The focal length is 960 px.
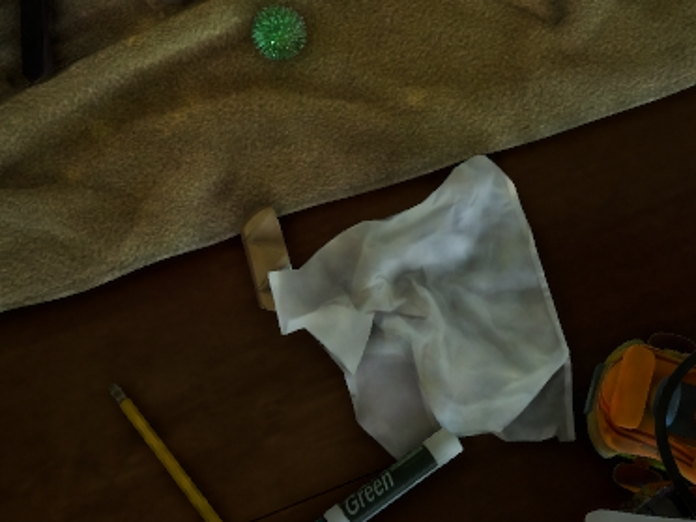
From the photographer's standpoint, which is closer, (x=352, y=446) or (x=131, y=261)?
(x=352, y=446)

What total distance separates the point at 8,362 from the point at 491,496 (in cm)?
33.1

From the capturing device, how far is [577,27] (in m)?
0.68

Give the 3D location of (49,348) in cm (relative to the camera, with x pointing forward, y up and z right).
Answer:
(65.0, -5.9, -20.0)

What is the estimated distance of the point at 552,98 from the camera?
0.66m

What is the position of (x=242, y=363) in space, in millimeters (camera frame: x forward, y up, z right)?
(634, -68, -70)

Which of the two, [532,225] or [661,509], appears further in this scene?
[532,225]

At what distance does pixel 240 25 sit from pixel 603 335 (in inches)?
13.30

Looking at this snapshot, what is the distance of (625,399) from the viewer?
542 mm

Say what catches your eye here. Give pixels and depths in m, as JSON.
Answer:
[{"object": "tan strip", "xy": [270, 242], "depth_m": 0.646}, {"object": "green marker", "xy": [427, 457], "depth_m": 0.588}, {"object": "white crumpled sheet", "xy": [453, 274], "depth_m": 0.624}]

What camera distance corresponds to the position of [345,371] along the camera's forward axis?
61.9 cm

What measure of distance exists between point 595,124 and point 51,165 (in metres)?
0.38

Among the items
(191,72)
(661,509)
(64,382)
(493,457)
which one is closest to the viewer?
(661,509)

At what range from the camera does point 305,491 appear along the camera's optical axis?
1.989 ft

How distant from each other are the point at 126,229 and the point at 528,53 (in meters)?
0.30

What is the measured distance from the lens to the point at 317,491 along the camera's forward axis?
0.60m

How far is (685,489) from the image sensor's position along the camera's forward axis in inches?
14.28

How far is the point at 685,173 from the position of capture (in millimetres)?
645
